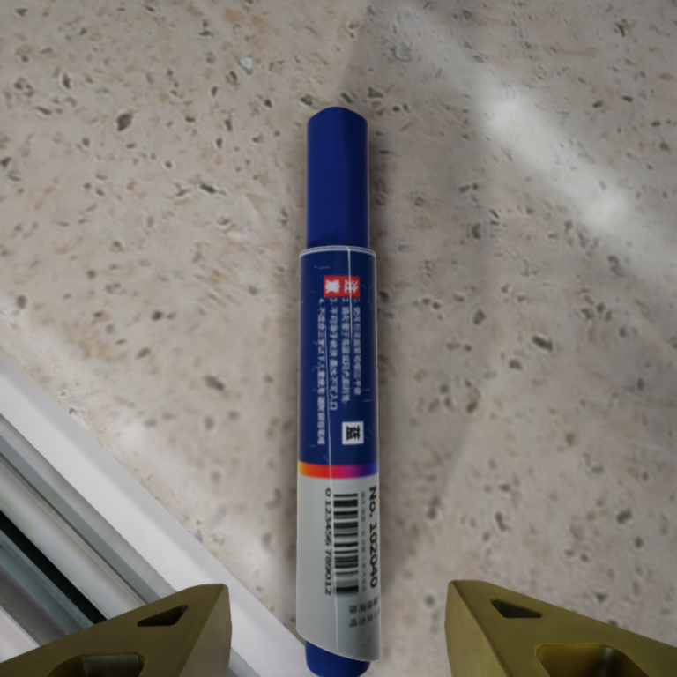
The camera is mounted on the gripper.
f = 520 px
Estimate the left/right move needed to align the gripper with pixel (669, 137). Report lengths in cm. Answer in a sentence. In the left-right direction, pixel (669, 137) is displaced from the claw by 9.0 cm right.
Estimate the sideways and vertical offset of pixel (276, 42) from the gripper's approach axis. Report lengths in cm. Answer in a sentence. Aligning the claw with pixel (276, 42) in the gripper's own frame takes 1.5 cm left and 10.2 cm up.
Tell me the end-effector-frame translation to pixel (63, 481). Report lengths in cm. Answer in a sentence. Using the gripper's own axes, the move from the fingertips to pixel (63, 481) is 8.3 cm left, 2.1 cm down and 6.8 cm forward.
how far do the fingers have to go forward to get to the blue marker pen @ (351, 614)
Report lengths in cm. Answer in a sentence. For the fingertips to be even with the blue marker pen @ (351, 614), the arm must advance 1.7 cm.
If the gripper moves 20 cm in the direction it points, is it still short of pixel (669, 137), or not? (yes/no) No.
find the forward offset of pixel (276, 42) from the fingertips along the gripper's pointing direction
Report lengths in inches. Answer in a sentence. In the pointing direction, the distance still to close between the jaws and pixel (276, 42) is 3.5 in.
